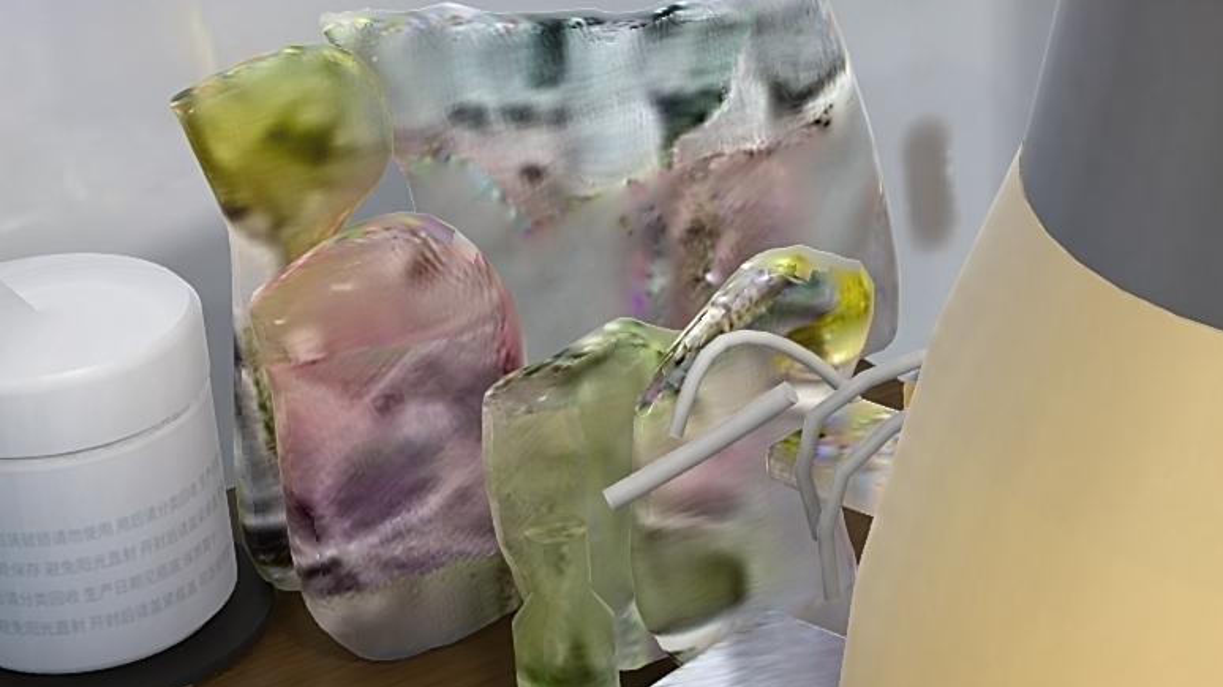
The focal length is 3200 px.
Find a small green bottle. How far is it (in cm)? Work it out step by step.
Position in the image: (560, 623)
Edges: (513, 648), (616, 638)
Size in the image = √((616 - 513)² + (648 - 638)²) = 103 px
Physical size ≈ 2.3 cm
Depth = focal length · physical size / size in the image = 3200 · 2.3 / 103 = 71.5 cm
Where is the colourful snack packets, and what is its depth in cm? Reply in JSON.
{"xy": [380, 506], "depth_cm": 75.5}
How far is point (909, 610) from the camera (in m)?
0.363
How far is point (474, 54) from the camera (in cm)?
79.7
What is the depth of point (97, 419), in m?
0.737
